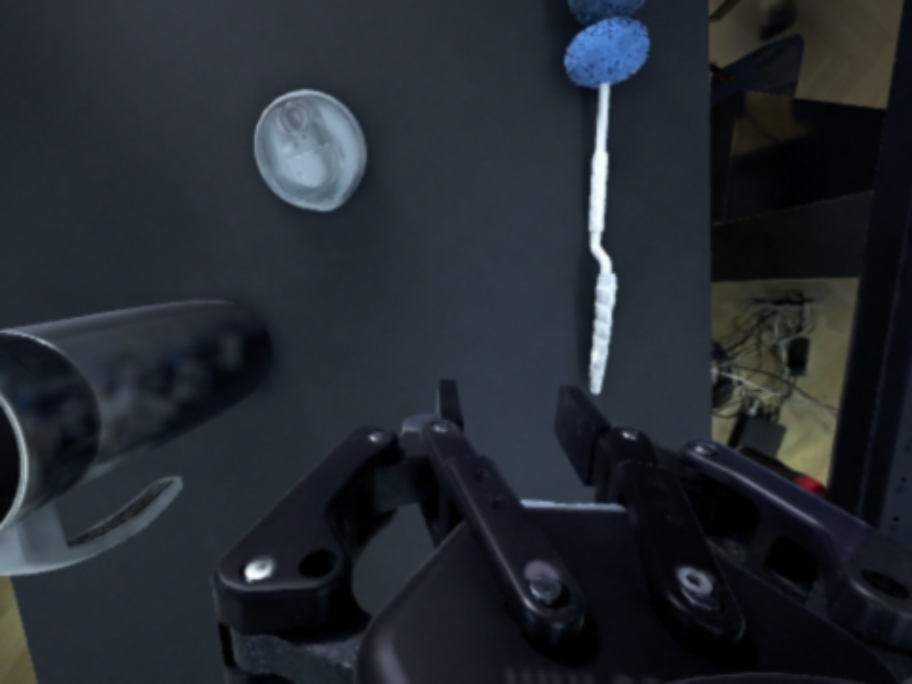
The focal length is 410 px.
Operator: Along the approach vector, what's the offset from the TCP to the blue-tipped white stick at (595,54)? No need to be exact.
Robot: 8 inches
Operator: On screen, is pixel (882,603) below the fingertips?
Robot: yes
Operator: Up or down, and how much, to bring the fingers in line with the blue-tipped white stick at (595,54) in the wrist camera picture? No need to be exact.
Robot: up: 7 inches
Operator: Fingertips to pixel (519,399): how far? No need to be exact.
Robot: 9 inches
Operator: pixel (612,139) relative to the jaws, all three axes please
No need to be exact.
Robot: right: 5 inches; up: 5 inches; forward: 9 inches
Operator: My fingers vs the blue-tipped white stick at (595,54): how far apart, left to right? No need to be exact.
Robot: right: 4 inches
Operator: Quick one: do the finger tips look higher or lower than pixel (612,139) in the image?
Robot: lower
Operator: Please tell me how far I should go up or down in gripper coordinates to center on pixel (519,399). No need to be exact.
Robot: down: 4 inches
